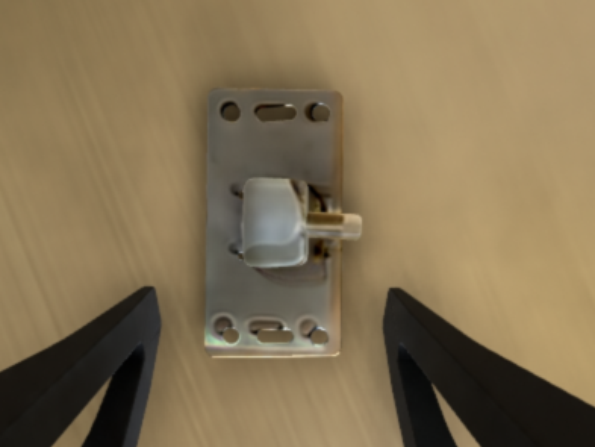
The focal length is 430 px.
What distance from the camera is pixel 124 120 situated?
127 millimetres

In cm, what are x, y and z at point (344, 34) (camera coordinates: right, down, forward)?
(1.4, -5.7, 13.0)

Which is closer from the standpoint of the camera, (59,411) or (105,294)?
(59,411)

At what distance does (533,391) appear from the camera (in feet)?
0.210

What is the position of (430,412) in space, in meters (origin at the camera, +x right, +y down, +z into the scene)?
(0.030, 0.042, 0.097)

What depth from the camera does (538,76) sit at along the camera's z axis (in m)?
0.132

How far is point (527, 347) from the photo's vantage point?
130mm

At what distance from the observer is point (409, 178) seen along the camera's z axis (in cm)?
13.0

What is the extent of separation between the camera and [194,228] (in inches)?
5.01

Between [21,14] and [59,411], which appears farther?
[21,14]

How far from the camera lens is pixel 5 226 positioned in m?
0.125

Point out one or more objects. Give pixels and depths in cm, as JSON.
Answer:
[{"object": "metal plate", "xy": [305, 256], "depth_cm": 11.4}]

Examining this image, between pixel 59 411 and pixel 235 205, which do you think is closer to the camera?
pixel 59 411

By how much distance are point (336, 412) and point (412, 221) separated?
0.201ft

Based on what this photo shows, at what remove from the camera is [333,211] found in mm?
123

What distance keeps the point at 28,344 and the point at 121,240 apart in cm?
4.2

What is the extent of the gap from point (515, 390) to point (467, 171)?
0.080 metres

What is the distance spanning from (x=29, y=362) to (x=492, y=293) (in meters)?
0.120
